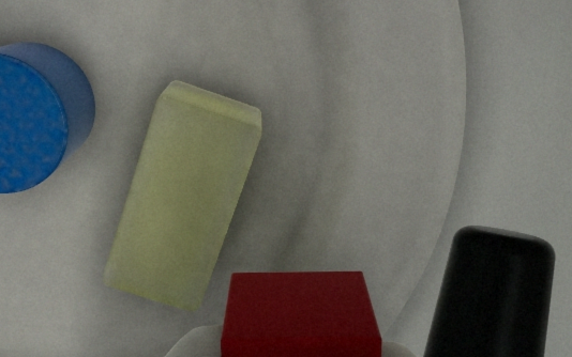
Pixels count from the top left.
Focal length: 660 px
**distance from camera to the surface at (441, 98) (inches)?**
About 5.1 inches

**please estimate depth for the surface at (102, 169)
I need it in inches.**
About 5.6 inches

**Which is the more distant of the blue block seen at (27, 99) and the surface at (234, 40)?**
The surface at (234, 40)

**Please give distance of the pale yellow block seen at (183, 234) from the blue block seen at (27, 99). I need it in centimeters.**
About 3.7 centimeters

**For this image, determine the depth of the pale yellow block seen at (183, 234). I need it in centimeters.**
About 12.5 centimeters

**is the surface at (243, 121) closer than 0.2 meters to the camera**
Yes

